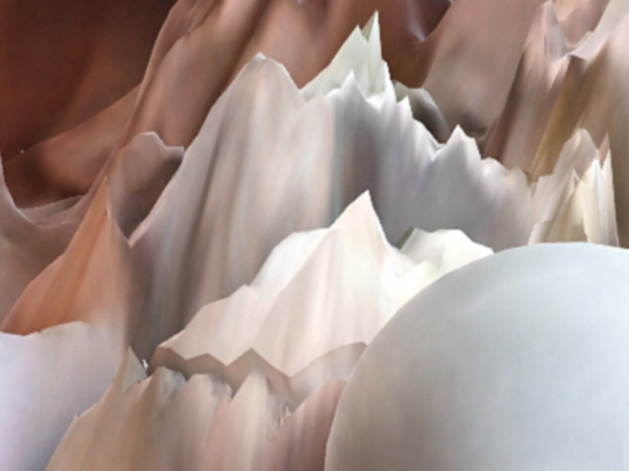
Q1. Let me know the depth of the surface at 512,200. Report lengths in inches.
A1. 27.5 in

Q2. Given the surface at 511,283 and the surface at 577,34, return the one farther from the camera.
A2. the surface at 577,34

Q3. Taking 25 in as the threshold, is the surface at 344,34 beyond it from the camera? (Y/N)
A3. Y

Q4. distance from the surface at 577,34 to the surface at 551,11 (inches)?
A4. 0.3 in

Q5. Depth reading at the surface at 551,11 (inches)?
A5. 28.7 in

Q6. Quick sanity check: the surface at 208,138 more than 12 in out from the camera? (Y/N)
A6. Y

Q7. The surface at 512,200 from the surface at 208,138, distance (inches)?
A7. 2.4 in

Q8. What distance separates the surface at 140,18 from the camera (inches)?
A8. 35.3 in

